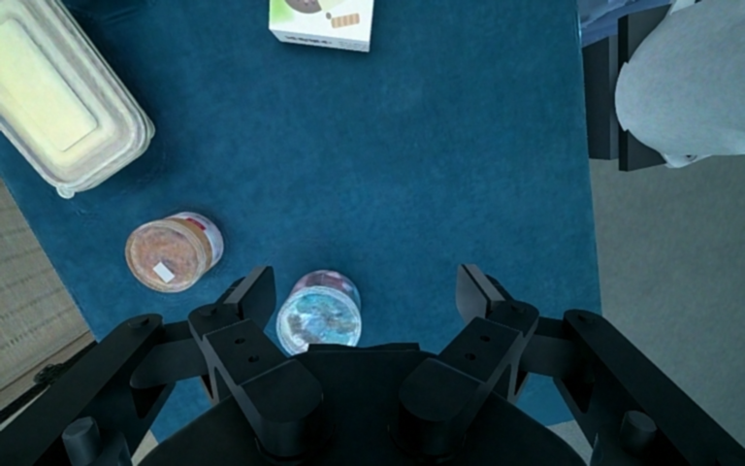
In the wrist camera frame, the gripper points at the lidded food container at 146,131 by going up.
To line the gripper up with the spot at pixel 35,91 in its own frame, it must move 0.108 m up.
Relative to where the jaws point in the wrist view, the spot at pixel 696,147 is 0.057 m up.
